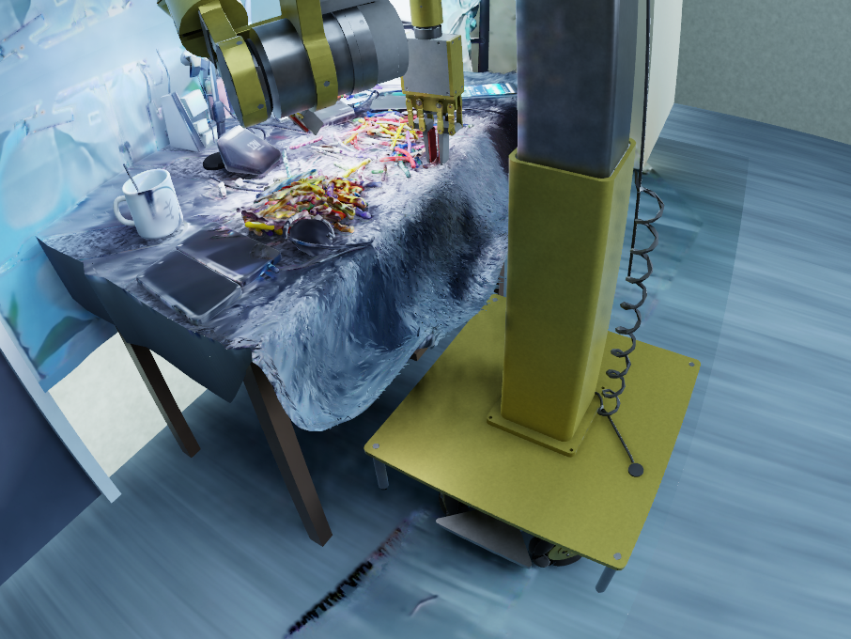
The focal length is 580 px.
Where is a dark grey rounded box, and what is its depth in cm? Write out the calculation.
Pixel: (235, 145)
Edges: (219, 139), (267, 169)
Apparent span = √((267 − 219)² + (169 − 139)²) = 57 px
Actual span ≈ 9.9 cm
Distance from the camera = focal length × actual span ÷ apparent span = 580 × 9.9 ÷ 57 = 100.7 cm
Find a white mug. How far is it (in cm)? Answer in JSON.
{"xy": [155, 218], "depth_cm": 83.5}
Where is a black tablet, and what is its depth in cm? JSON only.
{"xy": [200, 287], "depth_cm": 72.4}
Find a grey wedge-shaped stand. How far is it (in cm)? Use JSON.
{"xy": [192, 102], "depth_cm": 110.3}
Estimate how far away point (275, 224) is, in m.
0.806
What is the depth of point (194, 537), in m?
1.141
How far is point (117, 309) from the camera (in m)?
0.828
